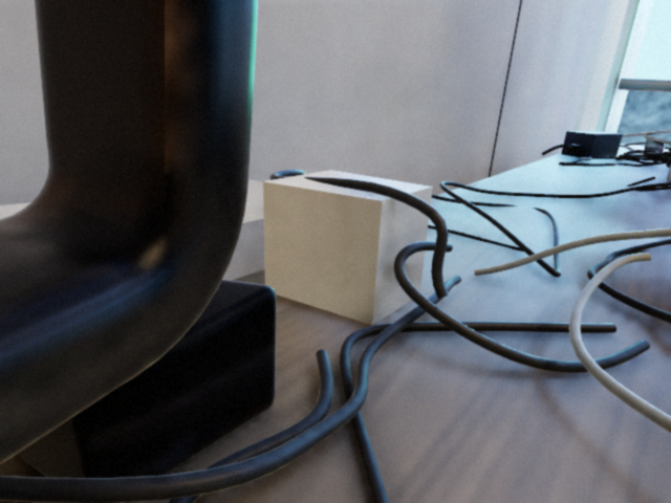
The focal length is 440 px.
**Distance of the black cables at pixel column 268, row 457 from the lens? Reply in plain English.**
Roughly 87 mm.

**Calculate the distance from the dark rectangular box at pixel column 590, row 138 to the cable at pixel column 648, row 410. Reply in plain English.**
Around 758 mm, point to point.

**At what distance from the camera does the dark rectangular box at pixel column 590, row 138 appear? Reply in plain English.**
It's 738 mm away.

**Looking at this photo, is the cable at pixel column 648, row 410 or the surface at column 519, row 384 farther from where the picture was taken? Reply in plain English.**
I'd go with the surface at column 519, row 384.

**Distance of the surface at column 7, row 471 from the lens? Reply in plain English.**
105 mm, roughly.

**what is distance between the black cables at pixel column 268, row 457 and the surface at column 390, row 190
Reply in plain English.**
Roughly 103 mm in a straight line.

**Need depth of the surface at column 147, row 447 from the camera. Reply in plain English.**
Around 98 mm.

